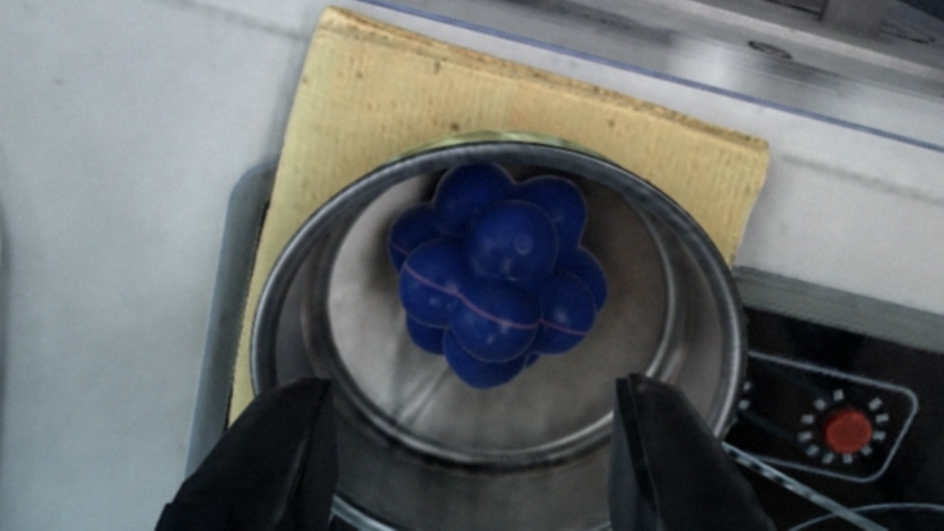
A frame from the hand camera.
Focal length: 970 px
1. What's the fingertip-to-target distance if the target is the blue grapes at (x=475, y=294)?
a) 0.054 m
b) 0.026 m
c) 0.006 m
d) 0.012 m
b
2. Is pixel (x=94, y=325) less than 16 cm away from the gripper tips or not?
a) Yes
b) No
a
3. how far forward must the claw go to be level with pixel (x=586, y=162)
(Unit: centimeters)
2.6 cm
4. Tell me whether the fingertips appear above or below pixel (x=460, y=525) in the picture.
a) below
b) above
b
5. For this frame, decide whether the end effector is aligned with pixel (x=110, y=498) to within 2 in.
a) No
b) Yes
a
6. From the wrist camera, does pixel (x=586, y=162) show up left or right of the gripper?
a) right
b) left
a
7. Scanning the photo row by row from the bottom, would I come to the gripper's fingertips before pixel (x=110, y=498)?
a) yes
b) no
b
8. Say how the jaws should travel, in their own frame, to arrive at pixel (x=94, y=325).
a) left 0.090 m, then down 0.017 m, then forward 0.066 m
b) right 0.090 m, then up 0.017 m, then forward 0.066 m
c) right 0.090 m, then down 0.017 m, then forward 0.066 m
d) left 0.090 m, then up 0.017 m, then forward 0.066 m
a
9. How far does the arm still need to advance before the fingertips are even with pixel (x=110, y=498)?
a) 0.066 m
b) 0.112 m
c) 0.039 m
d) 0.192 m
a
